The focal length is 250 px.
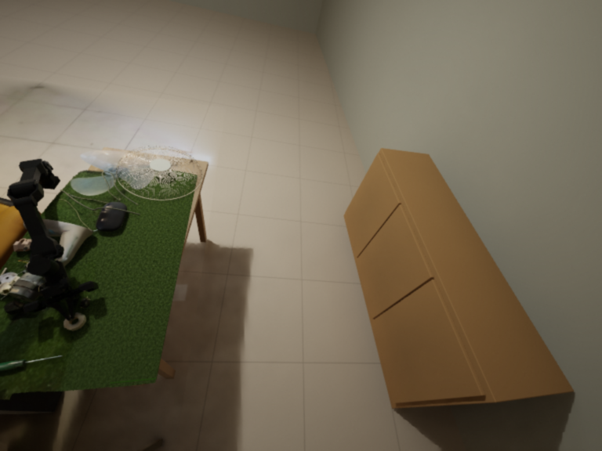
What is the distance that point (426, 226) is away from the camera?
145.2 cm

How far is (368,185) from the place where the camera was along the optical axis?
1.965m

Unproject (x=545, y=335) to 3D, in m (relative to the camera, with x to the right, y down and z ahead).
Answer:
(1.126, 0.506, 1.164)

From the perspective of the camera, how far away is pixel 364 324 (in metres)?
1.865

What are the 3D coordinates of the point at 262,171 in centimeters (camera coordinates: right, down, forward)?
(-39.2, -55.3, 260.9)

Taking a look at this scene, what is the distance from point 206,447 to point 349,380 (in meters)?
0.868

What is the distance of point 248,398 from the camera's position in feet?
4.781

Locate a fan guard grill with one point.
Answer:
[159, 163]

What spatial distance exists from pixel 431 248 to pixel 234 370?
1.340 meters

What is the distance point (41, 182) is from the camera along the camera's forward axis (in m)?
1.157

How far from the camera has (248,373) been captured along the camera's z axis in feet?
5.011

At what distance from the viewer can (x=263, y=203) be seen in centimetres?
235.3

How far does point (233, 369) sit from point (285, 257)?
85.7cm

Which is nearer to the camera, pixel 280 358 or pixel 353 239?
pixel 280 358

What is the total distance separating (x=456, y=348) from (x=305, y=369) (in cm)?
90.2

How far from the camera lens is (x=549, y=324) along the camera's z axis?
115.4 centimetres

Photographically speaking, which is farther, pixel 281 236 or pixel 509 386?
pixel 281 236

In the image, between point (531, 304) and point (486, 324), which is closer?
point (486, 324)
